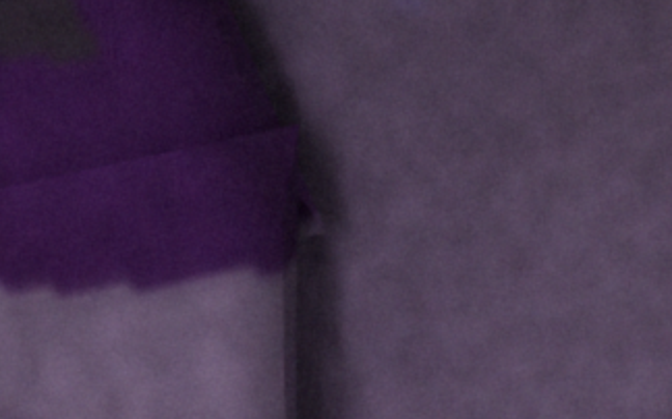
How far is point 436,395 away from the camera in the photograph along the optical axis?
0.119m

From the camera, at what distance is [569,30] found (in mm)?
107

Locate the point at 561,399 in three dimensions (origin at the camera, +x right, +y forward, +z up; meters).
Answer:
(0.020, 0.120, -0.017)

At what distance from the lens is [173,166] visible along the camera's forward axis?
97mm

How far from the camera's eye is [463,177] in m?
0.111

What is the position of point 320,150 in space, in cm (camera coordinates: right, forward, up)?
(-0.1, 10.8, 0.5)

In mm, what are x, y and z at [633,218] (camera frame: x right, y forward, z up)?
(25, 114, -1)

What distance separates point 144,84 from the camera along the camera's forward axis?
96mm

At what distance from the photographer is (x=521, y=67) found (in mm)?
107

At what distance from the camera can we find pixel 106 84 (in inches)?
3.75

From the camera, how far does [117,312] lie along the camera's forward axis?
9.8 centimetres

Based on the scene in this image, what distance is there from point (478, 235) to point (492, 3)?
20 mm

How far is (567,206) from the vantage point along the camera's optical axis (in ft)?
0.370
